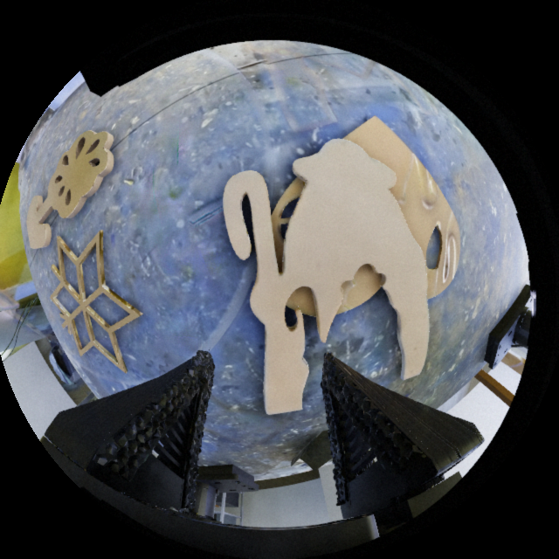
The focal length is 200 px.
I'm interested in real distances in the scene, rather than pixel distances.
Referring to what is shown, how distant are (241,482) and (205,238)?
0.32m

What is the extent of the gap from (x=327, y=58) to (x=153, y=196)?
19.5 centimetres

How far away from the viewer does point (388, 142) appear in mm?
115

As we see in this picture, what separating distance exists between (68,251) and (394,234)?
29.1 centimetres

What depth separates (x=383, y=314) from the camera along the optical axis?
152 millimetres

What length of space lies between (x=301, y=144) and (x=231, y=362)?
0.18 meters

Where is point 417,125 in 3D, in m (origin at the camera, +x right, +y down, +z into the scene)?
(0.128, -0.143, 0.114)

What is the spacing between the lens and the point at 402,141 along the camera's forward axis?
114mm

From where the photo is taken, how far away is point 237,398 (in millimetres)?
163

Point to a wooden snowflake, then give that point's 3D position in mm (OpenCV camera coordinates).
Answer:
(119,359), at (-160, 80, 142)

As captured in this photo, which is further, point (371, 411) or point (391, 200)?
point (391, 200)

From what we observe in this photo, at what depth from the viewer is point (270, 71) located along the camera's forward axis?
0.10 m

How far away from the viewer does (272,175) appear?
12.2cm

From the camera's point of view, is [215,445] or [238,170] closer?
[238,170]

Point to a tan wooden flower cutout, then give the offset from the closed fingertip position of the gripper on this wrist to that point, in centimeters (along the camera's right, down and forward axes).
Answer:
[76, 182], offset (-17.9, -13.1, 0.4)

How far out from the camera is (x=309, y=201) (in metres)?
0.12

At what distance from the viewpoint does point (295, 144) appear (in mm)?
118

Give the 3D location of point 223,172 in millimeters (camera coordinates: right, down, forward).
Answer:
(-39, -74, 120)

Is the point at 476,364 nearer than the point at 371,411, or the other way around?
the point at 371,411
